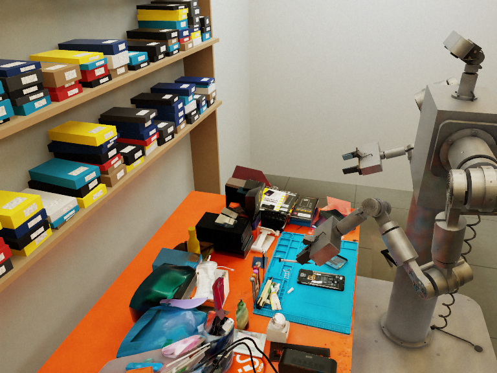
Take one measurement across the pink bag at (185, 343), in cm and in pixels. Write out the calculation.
Actual span ≈ 10.5 cm
Edge pixels: (163, 355), (203, 335)
Apparent span = √((203 - 163)² + (355 - 335)²) = 45 px
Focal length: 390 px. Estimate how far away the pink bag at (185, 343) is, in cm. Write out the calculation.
Distance = focal length × actual span / apparent span = 390 × 10.5 / 45 = 91.0 cm
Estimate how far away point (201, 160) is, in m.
2.346
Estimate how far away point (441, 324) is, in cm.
157.9
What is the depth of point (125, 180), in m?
1.323
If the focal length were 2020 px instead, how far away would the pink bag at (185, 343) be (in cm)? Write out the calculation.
Distance = focal length × actual span / apparent span = 2020 × 10.5 / 45 = 471.3 cm
